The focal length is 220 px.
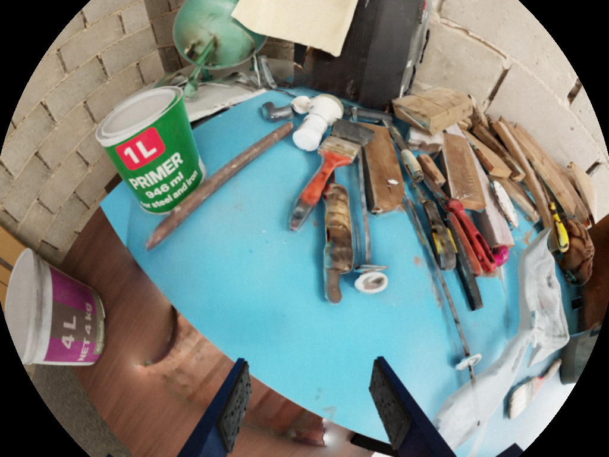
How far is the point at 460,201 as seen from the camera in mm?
259

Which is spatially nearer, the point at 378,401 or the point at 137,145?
the point at 378,401

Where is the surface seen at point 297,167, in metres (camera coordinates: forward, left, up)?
(0.289, 0.010, 0.084)

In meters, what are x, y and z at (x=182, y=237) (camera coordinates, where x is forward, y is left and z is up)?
(0.220, 0.139, -0.010)

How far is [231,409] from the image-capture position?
0.07m

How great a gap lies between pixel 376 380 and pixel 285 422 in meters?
0.27

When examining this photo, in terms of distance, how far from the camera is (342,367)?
166 millimetres

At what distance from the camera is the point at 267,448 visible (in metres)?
0.21

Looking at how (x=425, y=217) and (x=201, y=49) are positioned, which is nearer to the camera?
(x=425, y=217)

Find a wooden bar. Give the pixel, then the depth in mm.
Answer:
(504,154), 289 mm

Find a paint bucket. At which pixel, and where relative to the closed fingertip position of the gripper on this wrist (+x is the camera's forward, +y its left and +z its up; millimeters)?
[85, 324], offset (123, 419, -94)

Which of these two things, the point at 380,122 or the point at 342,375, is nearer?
the point at 342,375

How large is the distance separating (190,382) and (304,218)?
0.33 meters

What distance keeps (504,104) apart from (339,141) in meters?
0.52

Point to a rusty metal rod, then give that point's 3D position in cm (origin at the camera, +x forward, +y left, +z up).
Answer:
(250, 152), at (27.6, 7.4, 10.4)

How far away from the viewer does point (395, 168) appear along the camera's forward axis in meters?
0.28

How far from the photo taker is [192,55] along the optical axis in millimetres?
327

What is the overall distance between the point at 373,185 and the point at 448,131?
0.902ft

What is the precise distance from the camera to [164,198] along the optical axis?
0.21 m

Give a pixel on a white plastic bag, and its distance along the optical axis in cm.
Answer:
[538, 291], 18.1 cm

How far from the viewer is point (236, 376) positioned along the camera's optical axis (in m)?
0.09
